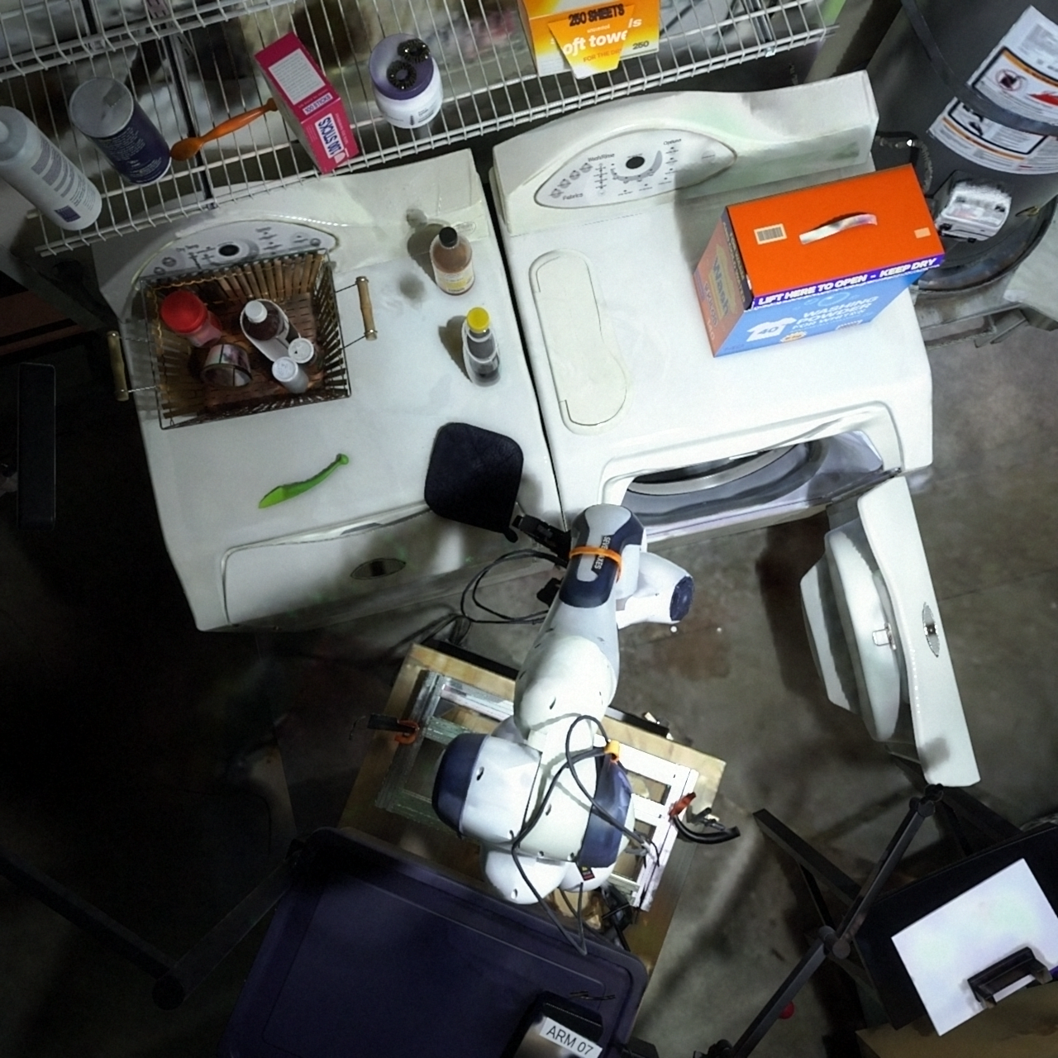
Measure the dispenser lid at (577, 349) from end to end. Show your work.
Actual size: about 30.4 cm
Opposite edges: (548, 261), (601, 422)
Apparent size = sqrt((601 - 548)^2 + (422 - 261)^2) = 169 px
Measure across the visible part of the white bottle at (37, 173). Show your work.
Actual size: about 7.8 cm
Opposite edges: (18, 192), (60, 151)
Apparent size = sqrt((60 - 18)^2 + (192 - 151)^2) = 59 px
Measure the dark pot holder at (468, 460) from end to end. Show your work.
Actual size: about 16.7 cm
Opposite edges: (466, 523), (494, 431)
Apparent size = sqrt((494 - 466)^2 + (523 - 431)^2) = 96 px
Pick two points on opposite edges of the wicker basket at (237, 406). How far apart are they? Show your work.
Actual size: about 43.1 cm
Opposite edges: (110, 362), (372, 316)
Apparent size = sqrt((372 - 110)^2 + (362 - 316)^2) = 266 px
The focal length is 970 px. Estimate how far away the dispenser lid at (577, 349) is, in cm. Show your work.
Distance = focal length * actual size / apparent size = 970 * 30.4 / 169 = 174.5 cm
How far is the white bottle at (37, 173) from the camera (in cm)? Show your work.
Distance = focal length * actual size / apparent size = 970 * 7.8 / 59 = 128.2 cm
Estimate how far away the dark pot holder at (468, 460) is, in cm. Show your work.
Distance = focal length * actual size / apparent size = 970 * 16.7 / 96 = 168.7 cm
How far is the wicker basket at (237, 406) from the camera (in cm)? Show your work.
Distance = focal length * actual size / apparent size = 970 * 43.1 / 266 = 157.2 cm
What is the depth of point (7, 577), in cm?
256.5
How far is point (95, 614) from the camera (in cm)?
255.6
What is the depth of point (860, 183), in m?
1.441
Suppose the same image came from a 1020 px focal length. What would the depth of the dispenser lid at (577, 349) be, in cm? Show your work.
Distance = focal length * actual size / apparent size = 1020 * 30.4 / 169 = 183.5 cm
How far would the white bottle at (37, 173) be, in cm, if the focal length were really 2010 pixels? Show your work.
Distance = focal length * actual size / apparent size = 2010 * 7.8 / 59 = 265.7 cm
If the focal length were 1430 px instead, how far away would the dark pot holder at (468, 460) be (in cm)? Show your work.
Distance = focal length * actual size / apparent size = 1430 * 16.7 / 96 = 248.8 cm
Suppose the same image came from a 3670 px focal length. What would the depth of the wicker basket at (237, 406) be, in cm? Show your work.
Distance = focal length * actual size / apparent size = 3670 * 43.1 / 266 = 594.7 cm
